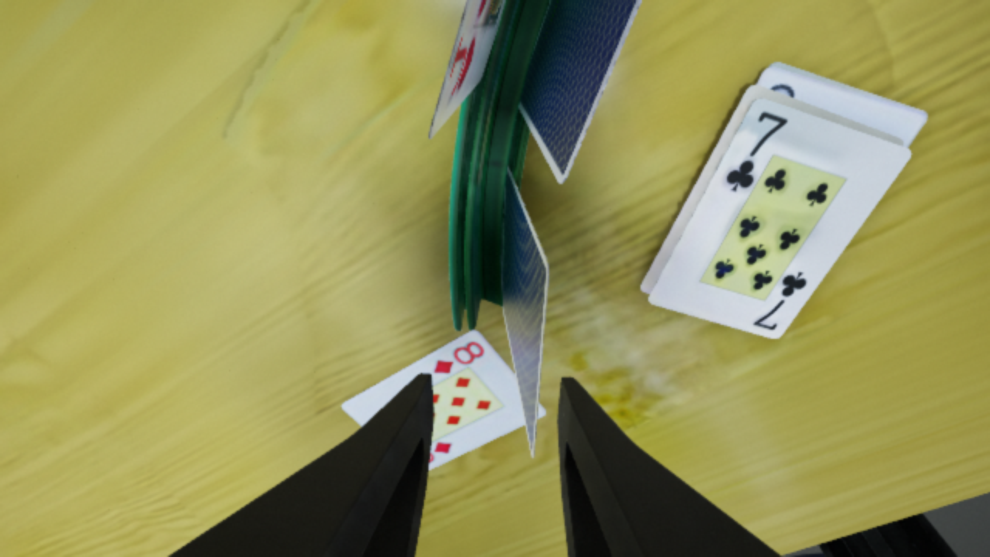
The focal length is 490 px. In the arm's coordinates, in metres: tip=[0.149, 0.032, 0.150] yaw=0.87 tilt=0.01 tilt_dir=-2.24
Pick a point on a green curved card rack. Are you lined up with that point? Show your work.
Green curved card rack: pixel (478, 266)
Spot straight below the gripper: (503, 236)
Offset right in the picture ≈ -0.009 m
Offset up in the picture ≈ -0.006 m
Picture right, in the arm's axes = (cos(yaw), sin(yaw)) = (cos(0.87), sin(0.87)) = (0.645, 0.764)
Picture up, in the arm's axes = (-sin(yaw), cos(yaw)) = (-0.764, 0.645)
Move = offset right × picture right + offset up × picture up = -0.009 × (0.645, 0.764) + (-0.006) × (-0.764, 0.645) = (-0.001, -0.011) m
Goal = tip + move = (0.149, 0.032) + (-0.001, -0.011) = (0.148, 0.021) m
Distance to move = √((-0.001)² + (-0.011)²) = 0.011 m
Lined up (within 0.02 m)? 0.011 < 0.02, so yes
